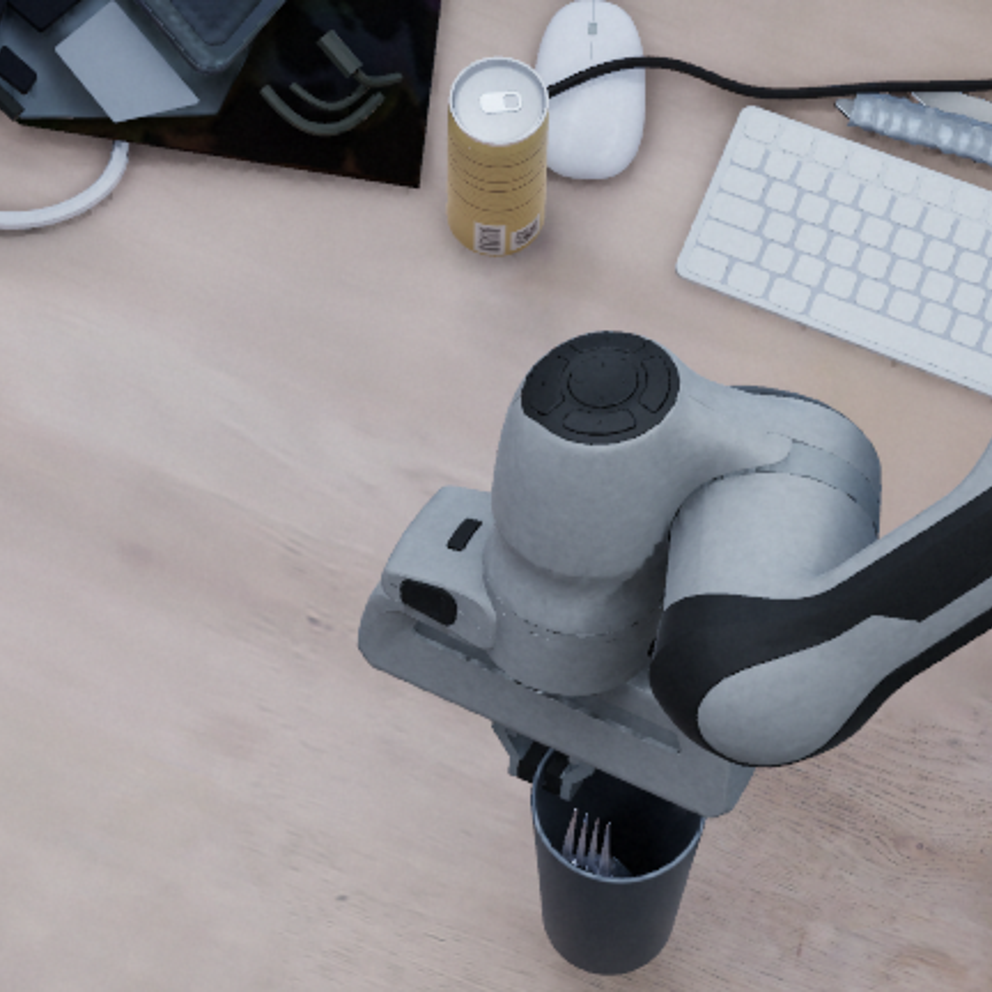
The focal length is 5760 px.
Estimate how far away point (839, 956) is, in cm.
298.6
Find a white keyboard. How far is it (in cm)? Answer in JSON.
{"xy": [970, 299], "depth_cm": 314.1}
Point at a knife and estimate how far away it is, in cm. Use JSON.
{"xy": [951, 138], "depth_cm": 317.9}
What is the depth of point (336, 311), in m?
3.12
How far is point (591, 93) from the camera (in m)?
3.16
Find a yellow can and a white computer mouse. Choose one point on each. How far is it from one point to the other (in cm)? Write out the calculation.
Yellow can: at (485, 205), depth ≈ 308.5 cm
White computer mouse: at (582, 127), depth ≈ 315.6 cm
Offset in the image plane ≈ 6.7 cm
Depth offset = 315.6 − 308.5 = 7.1 cm
Total distance = √(offset in the image plane² + depth offset²) = √(6.7² + 7.1²) = 9.8 cm
